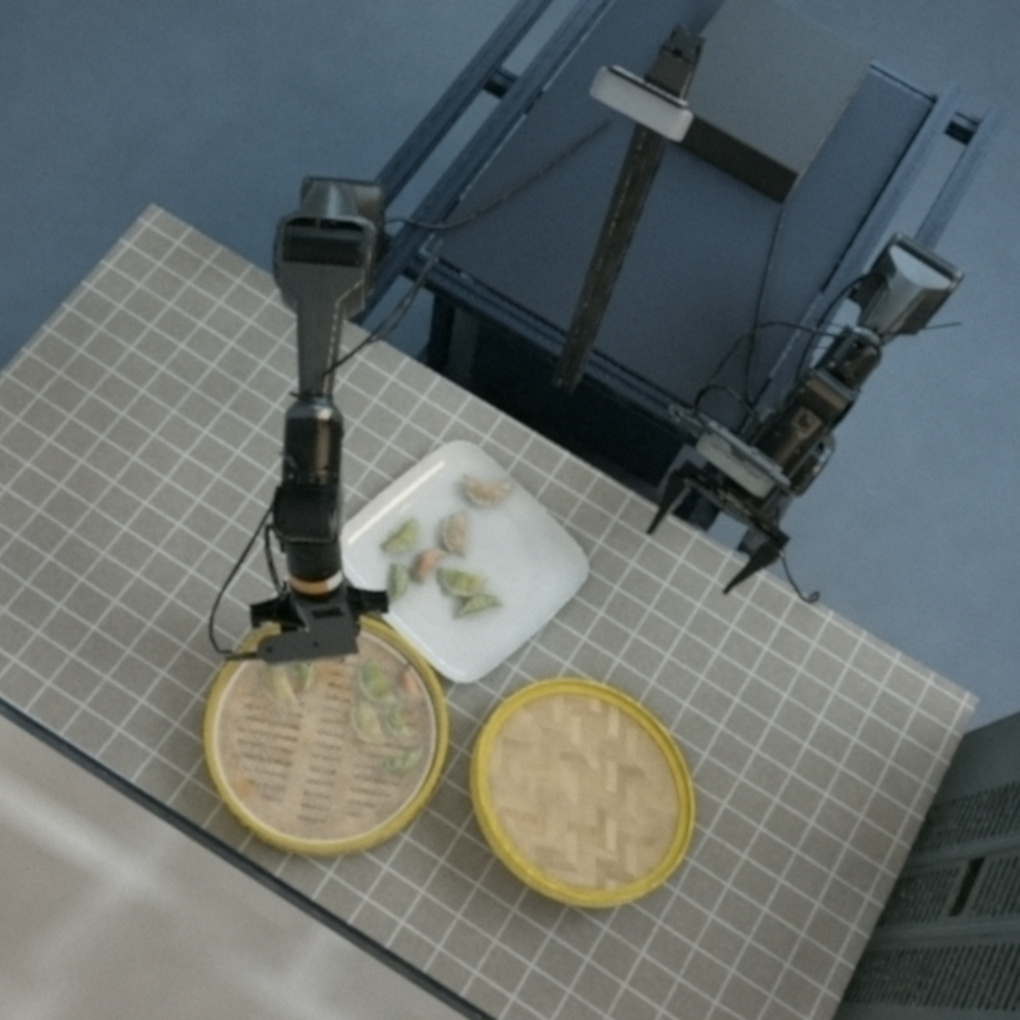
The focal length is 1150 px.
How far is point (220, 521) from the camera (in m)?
1.409
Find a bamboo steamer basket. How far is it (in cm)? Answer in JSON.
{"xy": [217, 692], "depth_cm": 127.3}
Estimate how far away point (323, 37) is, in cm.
259.1
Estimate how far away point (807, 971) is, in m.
1.312
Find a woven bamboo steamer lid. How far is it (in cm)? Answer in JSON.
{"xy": [598, 787], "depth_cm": 131.0}
